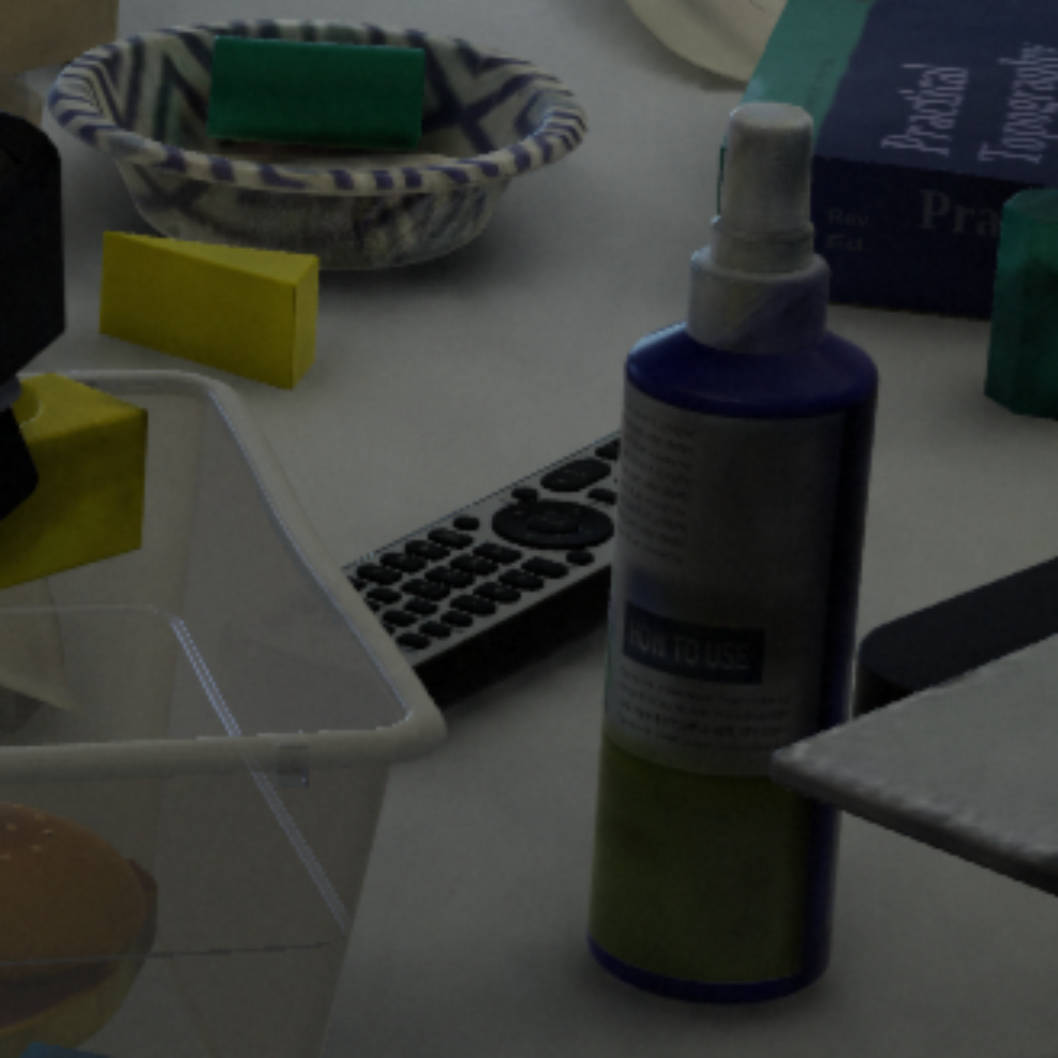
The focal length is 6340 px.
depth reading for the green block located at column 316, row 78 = 1.8 m
